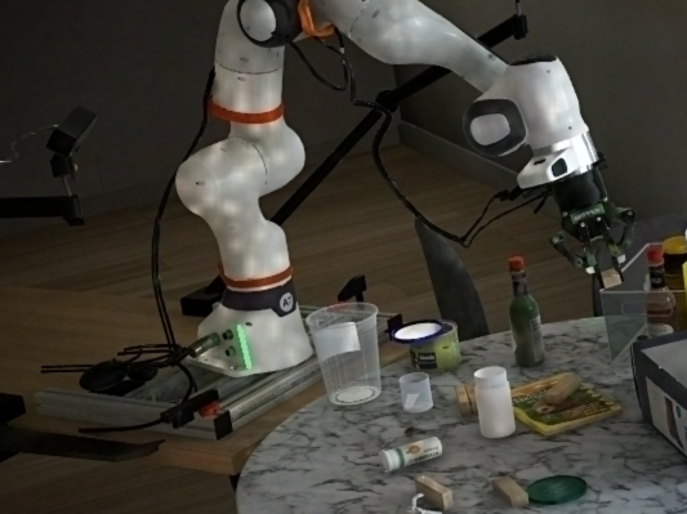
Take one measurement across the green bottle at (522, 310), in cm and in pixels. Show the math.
True span ≈ 15.9 cm
Edges: (517, 270), (531, 367)
Span in the image = √((531 − 517)² + (367 − 270)²) = 98 px
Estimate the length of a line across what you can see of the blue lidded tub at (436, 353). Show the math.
True span ≈ 8.2 cm
Edges: (408, 349), (458, 343)
Span in the image = √((458 − 408)² + (349 − 343)²) = 50 px
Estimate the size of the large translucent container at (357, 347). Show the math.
True span ≈ 16.6 cm
Edges: (340, 304), (345, 404)
Span in the image = √((345 − 340)² + (404 − 304)²) = 100 px
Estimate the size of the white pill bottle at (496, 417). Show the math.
True span ≈ 8.1 cm
Edges: (491, 385), (499, 437)
Span in the image = √((499 − 491)² + (437 − 385)²) = 53 px
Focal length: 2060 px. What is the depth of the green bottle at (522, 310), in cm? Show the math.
Depth = focal length × true span ÷ span in the image = 2060 × 15.9 ÷ 98 = 334.2 cm
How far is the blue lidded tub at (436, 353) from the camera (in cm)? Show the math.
Depth = focal length × true span ÷ span in the image = 2060 × 8.2 ÷ 50 = 337.8 cm
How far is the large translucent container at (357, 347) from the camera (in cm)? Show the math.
Depth = focal length × true span ÷ span in the image = 2060 × 16.6 ÷ 100 = 342.0 cm
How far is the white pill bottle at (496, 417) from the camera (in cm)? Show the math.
Depth = focal length × true span ÷ span in the image = 2060 × 8.1 ÷ 53 = 314.8 cm
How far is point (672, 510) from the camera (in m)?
2.698
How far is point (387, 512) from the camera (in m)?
2.831
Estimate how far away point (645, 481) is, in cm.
280.1
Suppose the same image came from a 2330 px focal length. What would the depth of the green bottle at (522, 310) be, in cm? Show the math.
Depth = focal length × true span ÷ span in the image = 2330 × 15.9 ÷ 98 = 378.0 cm
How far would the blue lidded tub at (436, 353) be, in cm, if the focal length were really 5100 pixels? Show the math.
Depth = focal length × true span ÷ span in the image = 5100 × 8.2 ÷ 50 = 836.4 cm
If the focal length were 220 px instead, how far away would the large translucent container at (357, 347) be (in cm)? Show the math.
Depth = focal length × true span ÷ span in the image = 220 × 16.6 ÷ 100 = 36.5 cm
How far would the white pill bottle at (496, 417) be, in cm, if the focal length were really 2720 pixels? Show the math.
Depth = focal length × true span ÷ span in the image = 2720 × 8.1 ÷ 53 = 415.7 cm
